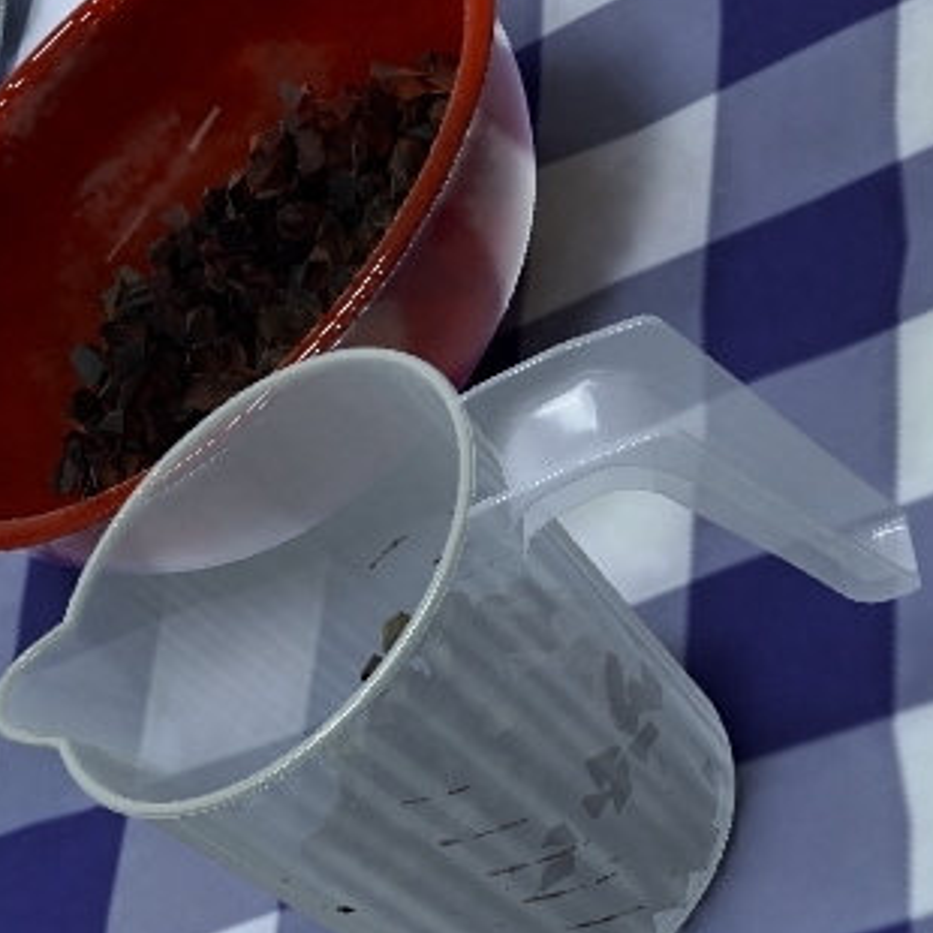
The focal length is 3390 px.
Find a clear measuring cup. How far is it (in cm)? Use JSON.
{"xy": [516, 693], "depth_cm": 50.3}
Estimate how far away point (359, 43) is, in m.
0.71
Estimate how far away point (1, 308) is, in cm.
72.2
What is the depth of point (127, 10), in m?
0.72
